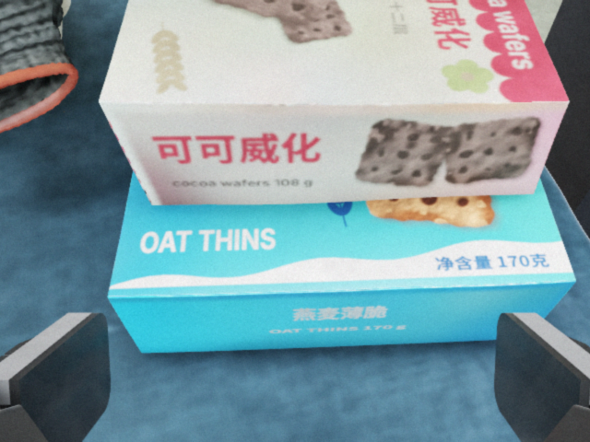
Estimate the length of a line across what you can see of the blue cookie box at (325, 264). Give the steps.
Physical size ≈ 16.0 cm
Edges: (115, 261), (572, 269)
Size in pixels = √((572 − 115)² + (269 − 261)²) = 457 px
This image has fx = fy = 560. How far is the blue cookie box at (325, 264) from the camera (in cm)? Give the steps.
Depth = focal length × physical size ÷ size in pixels = 560 × 16.0 ÷ 457 = 19.6 cm
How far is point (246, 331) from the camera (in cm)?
21.4
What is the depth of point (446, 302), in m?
0.201
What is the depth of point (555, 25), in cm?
48.6
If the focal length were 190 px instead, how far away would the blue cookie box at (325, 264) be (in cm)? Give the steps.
Depth = focal length × physical size ÷ size in pixels = 190 × 16.0 ÷ 457 = 6.7 cm
